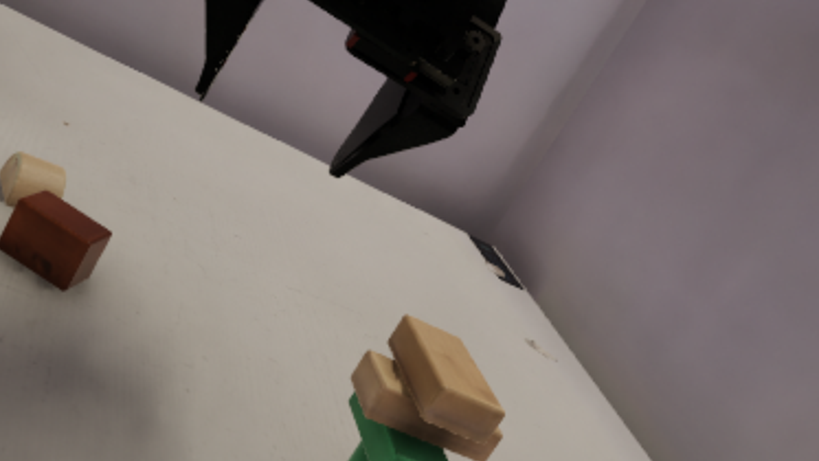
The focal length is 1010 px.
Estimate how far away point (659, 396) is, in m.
0.84
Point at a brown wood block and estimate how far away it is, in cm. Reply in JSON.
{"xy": [64, 257], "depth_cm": 53.1}
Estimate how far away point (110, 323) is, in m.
0.53
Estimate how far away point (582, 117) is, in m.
1.14
